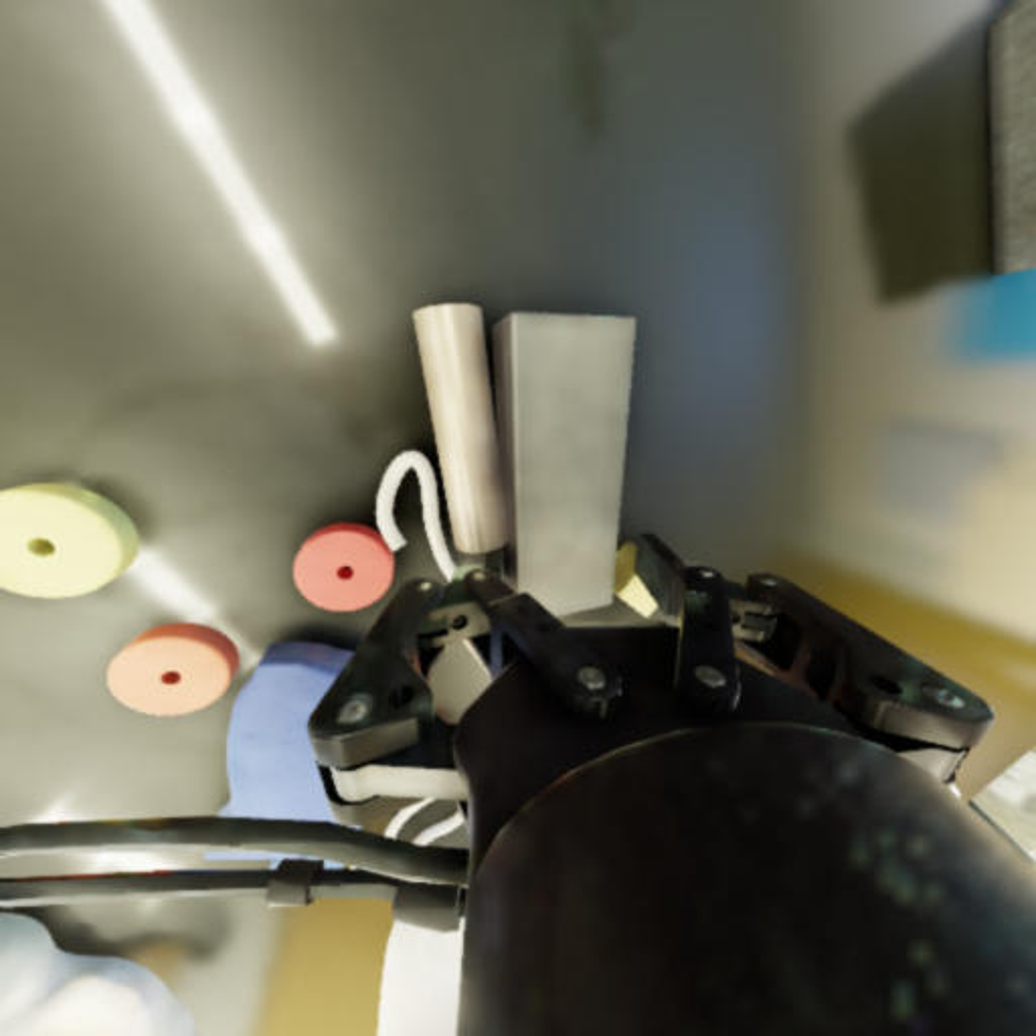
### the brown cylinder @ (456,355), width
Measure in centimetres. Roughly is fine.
2 cm

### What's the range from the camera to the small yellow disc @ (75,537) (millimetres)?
109 mm

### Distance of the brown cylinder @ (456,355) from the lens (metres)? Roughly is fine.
0.12 m

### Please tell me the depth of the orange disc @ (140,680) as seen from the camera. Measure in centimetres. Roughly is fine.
13 cm

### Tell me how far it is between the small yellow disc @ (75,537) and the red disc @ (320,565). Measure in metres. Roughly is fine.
0.07 m

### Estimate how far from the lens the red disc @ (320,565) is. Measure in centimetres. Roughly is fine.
14 cm

